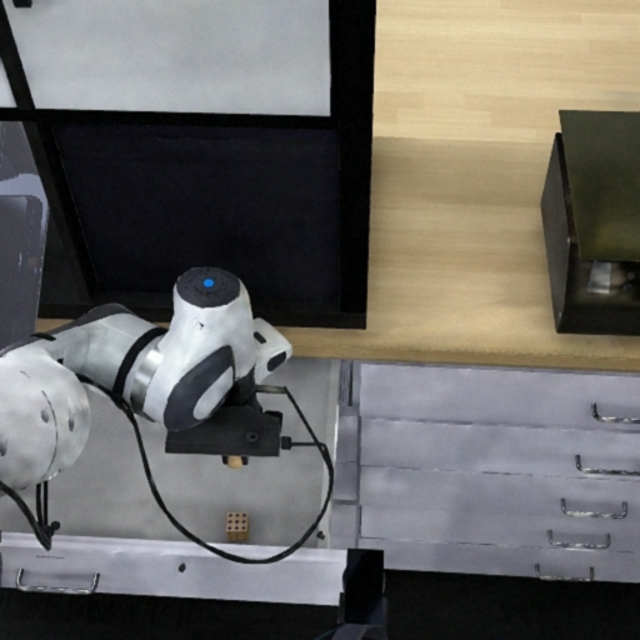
what is distance of the small cube located at (233, 528) to the camera
In feet, please.
4.8
the spot at pixel (335, 141) or the spot at pixel (598, 88) nearer to camera
spot at pixel (335, 141)
What's the camera's distance to the counter drawer located at (516, 444)? In feet, please.
5.4
how much further is the spot at pixel (538, 436) than the spot at pixel (135, 331) from the cam
In feet, please.
1.5
Give me the range from the camera to the spot at pixel (364, 238). In feet, please.
4.4
What's the range from the camera to the spot at pixel (163, 176)? In feet, please.
4.2
The small cube located at (233, 528) and the spot at pixel (538, 436): distance? In feet, please.
1.6
The spot at pixel (364, 238) to the counter drawer located at (516, 444), how far? In feet, please.
1.6
